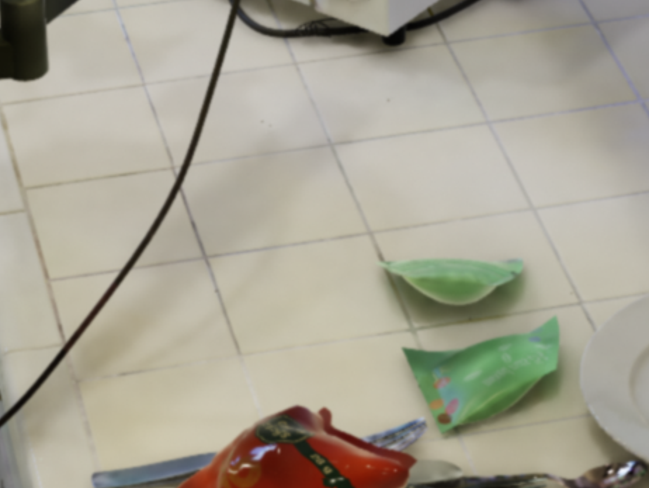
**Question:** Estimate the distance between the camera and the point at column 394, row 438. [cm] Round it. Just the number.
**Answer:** 186

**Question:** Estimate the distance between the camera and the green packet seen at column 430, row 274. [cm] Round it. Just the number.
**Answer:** 195

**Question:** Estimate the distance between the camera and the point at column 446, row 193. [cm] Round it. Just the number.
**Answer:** 209

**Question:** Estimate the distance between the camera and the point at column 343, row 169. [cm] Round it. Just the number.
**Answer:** 212

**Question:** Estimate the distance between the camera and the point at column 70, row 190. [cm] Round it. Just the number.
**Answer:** 211

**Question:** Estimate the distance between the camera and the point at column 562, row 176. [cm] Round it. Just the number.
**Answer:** 211

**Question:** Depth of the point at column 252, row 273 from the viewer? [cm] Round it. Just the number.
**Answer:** 202

